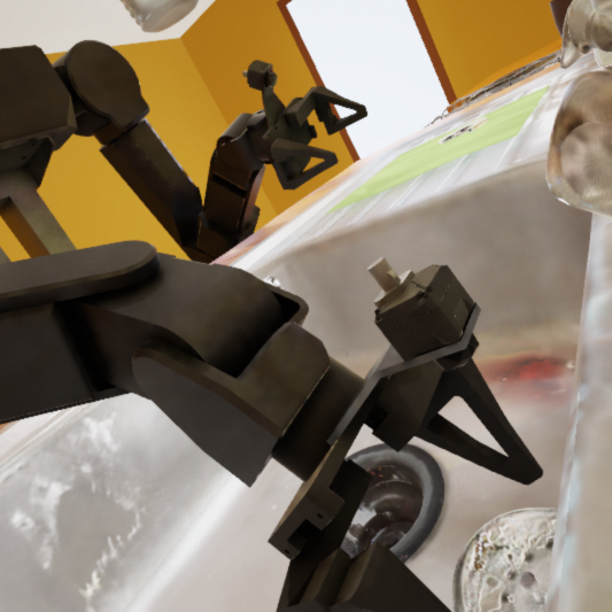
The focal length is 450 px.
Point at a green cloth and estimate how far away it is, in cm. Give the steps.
Pixel: (512, 121)
Edge pixels: (346, 196), (534, 109)
Apparent size = √((534 - 346)² + (196 - 109)²) = 207 px
Physical size ≈ 25.0 cm
Distance = focal length × physical size / apparent size = 450 × 25.0 / 207 = 54.3 cm
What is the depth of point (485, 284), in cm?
40.0
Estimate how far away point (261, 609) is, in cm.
28.7
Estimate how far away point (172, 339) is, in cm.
19.9
